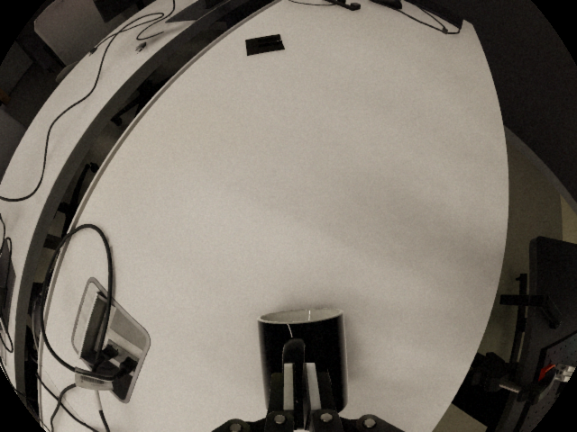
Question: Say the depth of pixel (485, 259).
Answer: 9.4 in.

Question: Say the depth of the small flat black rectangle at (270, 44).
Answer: 14.5 in.

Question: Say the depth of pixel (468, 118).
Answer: 12.3 in.

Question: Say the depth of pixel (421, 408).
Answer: 7.3 in.

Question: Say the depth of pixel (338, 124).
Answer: 12.0 in.

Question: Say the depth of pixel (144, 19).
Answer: 20.8 in.

